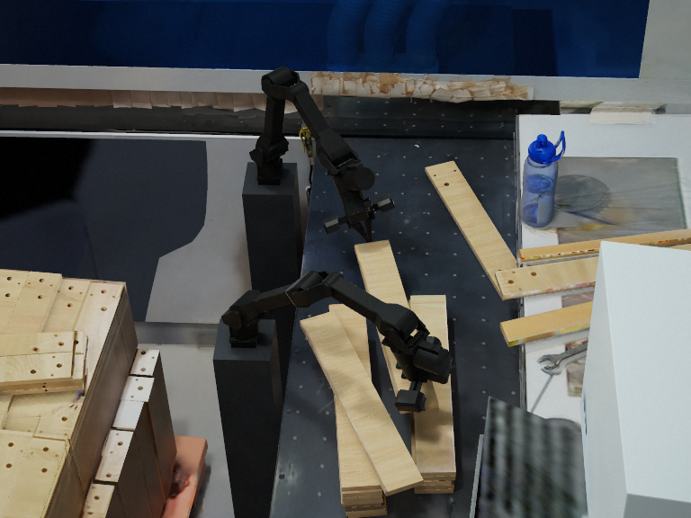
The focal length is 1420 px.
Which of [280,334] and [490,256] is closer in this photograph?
[490,256]

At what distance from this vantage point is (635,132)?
4.035 metres

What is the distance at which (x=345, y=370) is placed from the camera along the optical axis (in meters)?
3.372

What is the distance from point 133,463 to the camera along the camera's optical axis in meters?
3.891

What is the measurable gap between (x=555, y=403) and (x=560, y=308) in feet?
1.035

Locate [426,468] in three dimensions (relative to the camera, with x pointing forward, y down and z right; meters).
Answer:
(3.224, 0.476, 0.184)

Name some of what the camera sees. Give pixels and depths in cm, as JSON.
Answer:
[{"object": "piled board", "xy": [27, 490], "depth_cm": 339.4}, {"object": "narrow wood strip", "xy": [569, 252], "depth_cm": 365.5}, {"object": "wooden board", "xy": [351, 388], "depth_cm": 333.0}, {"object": "drilled light wood board", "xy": [475, 231], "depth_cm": 389.7}]

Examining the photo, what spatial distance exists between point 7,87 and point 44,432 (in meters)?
1.220

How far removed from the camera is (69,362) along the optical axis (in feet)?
11.853

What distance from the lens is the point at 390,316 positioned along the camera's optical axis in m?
3.065

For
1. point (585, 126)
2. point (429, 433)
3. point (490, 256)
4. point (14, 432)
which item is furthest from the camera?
point (585, 126)

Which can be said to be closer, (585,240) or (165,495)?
(585,240)

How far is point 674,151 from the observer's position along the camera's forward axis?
13.010 feet

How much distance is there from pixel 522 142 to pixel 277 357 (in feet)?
3.203

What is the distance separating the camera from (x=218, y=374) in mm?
3501

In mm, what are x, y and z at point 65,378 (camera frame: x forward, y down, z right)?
(3578, 300, -705)

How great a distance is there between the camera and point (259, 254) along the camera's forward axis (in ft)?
13.341

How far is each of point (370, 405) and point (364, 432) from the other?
8.2cm
